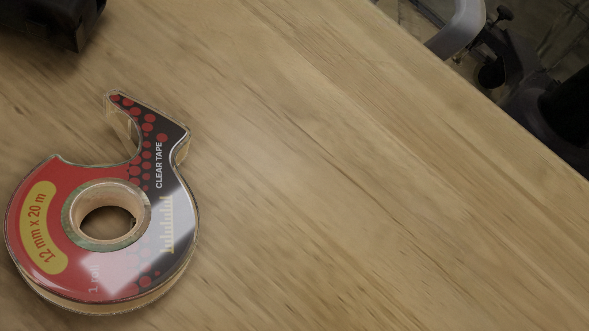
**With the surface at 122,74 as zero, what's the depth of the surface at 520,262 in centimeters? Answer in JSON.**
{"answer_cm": 3.7}

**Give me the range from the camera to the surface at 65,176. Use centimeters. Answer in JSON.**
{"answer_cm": 13.6}

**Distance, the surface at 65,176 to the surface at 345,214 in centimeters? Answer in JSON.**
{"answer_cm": 12.7}

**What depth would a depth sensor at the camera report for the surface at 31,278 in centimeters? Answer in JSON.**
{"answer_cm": 11.6}

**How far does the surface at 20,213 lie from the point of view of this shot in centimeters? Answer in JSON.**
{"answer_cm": 12.5}

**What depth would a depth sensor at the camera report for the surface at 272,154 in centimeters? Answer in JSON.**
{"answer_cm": 19.7}

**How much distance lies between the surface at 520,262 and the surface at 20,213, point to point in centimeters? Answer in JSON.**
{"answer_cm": 25.3}

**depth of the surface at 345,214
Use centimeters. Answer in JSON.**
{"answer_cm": 19.4}

